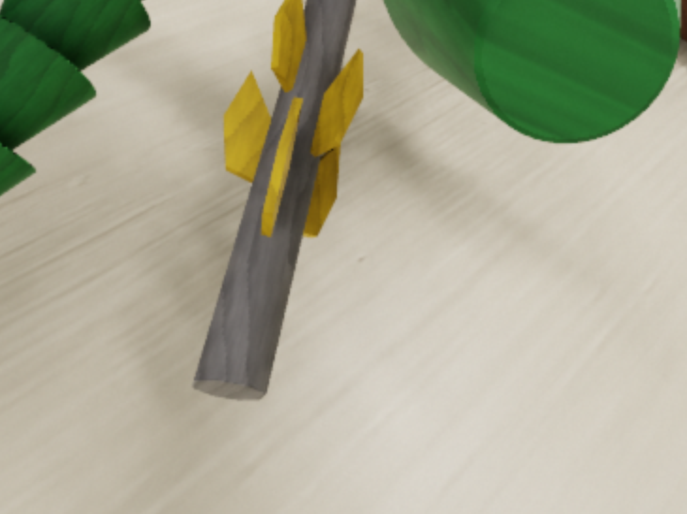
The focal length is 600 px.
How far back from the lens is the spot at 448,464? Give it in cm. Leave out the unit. 15.4
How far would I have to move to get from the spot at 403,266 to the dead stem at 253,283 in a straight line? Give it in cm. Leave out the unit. 9.9
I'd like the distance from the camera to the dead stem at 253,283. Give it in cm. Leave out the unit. 9.2
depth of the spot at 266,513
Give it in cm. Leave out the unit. 14.8
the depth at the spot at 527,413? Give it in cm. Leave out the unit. 16.2
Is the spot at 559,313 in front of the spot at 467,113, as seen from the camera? yes
